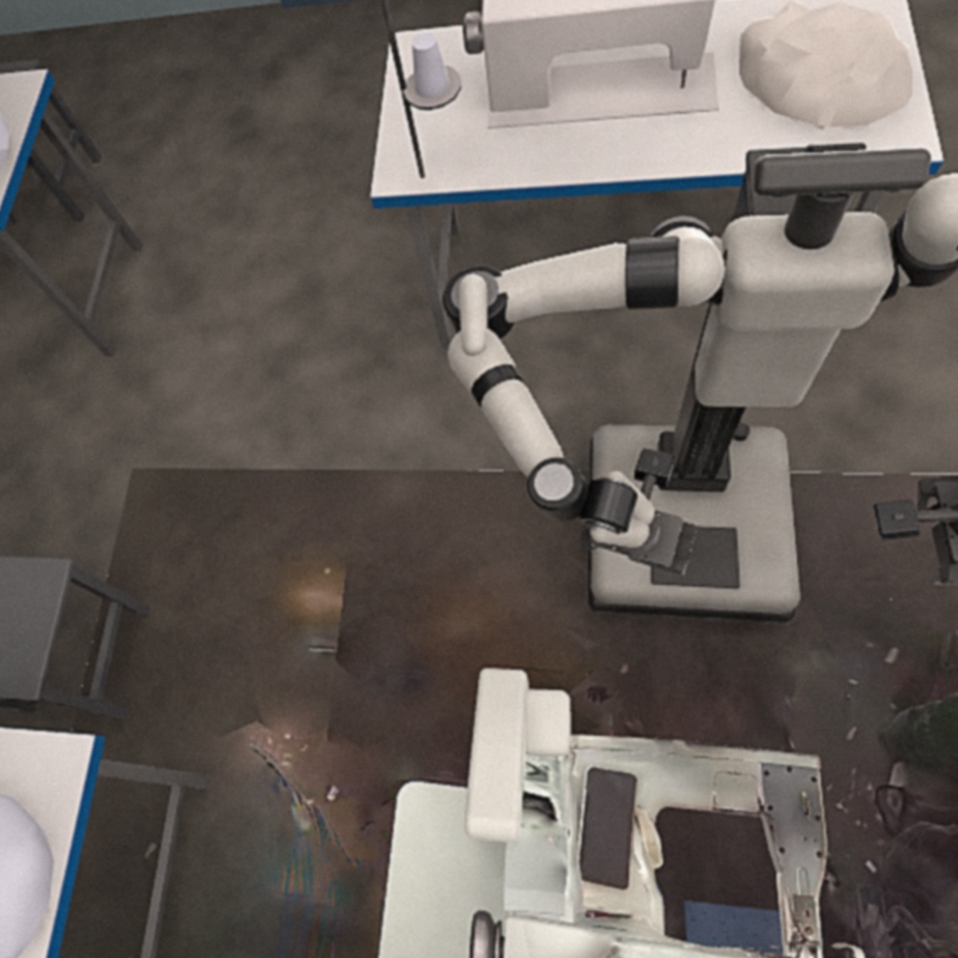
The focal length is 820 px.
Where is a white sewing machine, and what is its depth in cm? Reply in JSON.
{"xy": [594, 957], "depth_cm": 102.6}
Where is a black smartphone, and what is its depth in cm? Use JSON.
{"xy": [602, 833], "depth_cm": 125.3}
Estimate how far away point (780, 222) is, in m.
1.060
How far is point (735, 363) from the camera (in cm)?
126.9
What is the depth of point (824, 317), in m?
1.088
